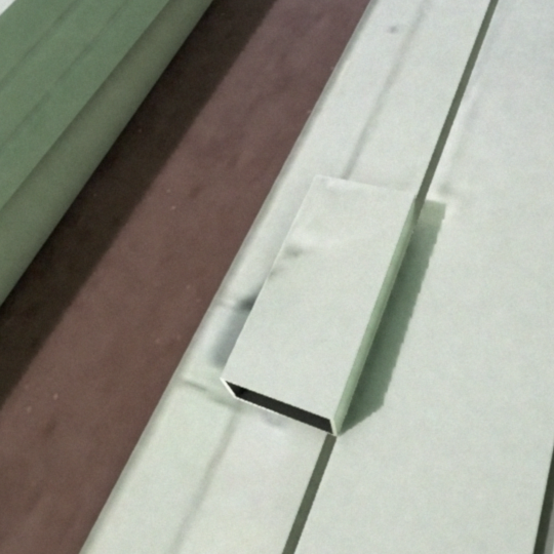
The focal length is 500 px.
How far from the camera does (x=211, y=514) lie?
0.540 ft

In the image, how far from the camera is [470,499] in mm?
156

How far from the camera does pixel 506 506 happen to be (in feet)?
0.50

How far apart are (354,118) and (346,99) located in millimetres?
15

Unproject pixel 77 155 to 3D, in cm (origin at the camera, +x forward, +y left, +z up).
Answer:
(29.7, 11.8, 7.2)

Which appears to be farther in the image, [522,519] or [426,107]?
[426,107]

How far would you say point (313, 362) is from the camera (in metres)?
0.16

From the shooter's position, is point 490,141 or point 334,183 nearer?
point 334,183

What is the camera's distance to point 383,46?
27.2 cm

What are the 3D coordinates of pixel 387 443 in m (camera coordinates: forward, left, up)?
(0.168, -0.037, -0.056)

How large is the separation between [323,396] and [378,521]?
0.04m

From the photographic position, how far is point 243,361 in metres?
0.17

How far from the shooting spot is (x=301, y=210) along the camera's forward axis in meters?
0.20

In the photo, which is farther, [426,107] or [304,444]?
[426,107]

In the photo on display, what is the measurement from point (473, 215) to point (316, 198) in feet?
0.22

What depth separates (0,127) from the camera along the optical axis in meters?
0.24

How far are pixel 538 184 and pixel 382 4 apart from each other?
14.7 centimetres
